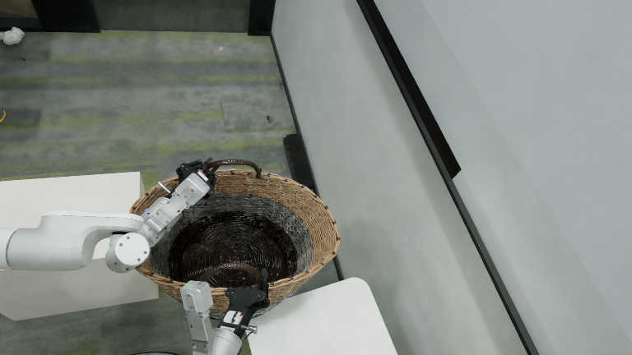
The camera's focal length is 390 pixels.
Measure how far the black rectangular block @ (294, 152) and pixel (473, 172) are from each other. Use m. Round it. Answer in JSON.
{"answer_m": 1.29}
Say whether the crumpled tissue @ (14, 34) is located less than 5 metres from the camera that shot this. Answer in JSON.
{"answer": true}
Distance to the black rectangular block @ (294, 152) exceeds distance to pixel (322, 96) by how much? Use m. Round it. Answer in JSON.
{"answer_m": 0.28}
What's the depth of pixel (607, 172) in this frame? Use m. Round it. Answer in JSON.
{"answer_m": 0.61}
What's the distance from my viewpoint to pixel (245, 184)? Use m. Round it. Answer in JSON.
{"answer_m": 0.97}
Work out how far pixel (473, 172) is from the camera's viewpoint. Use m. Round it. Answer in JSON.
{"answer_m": 0.90}
